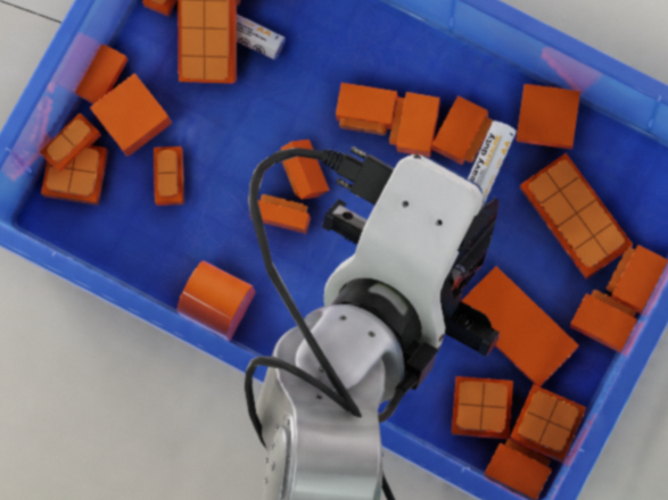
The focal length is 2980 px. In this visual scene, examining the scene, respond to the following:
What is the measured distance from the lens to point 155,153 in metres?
1.686

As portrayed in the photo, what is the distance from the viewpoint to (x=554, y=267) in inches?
65.90

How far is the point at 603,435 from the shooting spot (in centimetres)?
159.8

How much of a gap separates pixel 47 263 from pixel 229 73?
156 mm

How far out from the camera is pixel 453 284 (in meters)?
1.564

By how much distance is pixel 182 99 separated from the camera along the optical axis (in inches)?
66.96

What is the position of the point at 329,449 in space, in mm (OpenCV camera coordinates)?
(-2, 97, 1453)

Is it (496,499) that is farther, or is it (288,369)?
(496,499)

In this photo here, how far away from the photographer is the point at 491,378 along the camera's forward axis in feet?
5.466

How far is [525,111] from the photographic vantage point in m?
1.674

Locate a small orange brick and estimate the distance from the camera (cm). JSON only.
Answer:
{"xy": [172, 196], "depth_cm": 167.8}

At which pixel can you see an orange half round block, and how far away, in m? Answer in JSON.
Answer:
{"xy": [224, 309], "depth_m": 1.645}

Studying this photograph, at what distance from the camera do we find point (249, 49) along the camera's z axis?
5.588 ft

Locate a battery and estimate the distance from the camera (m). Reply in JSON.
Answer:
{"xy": [496, 153], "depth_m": 1.633}

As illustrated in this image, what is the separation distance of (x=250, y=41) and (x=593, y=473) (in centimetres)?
31.1

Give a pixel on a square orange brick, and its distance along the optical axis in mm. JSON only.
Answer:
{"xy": [491, 405], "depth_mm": 1649}

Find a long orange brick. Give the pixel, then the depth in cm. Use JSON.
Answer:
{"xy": [199, 56], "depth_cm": 168.3}

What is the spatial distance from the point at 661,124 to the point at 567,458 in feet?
0.634

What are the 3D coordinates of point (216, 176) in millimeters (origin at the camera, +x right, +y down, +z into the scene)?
(-66, -42, 1692)

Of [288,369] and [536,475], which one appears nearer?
[288,369]

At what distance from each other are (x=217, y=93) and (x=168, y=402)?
17.9 centimetres
